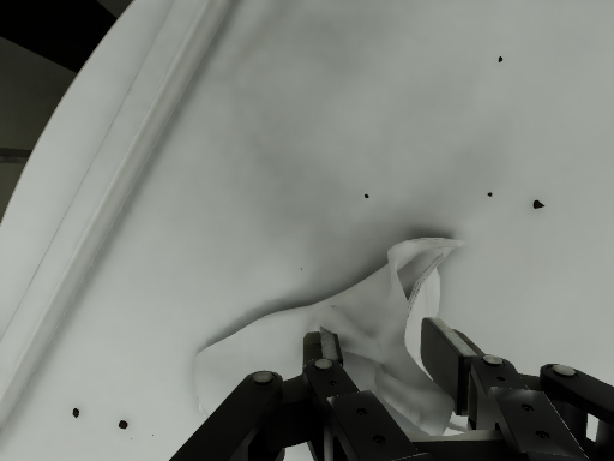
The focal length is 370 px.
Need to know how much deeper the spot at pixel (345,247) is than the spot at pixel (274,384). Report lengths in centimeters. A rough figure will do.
10
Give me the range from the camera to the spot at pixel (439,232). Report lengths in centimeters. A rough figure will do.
21
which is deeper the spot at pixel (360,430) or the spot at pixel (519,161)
spot at pixel (519,161)
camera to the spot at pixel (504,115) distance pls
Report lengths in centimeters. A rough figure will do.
20
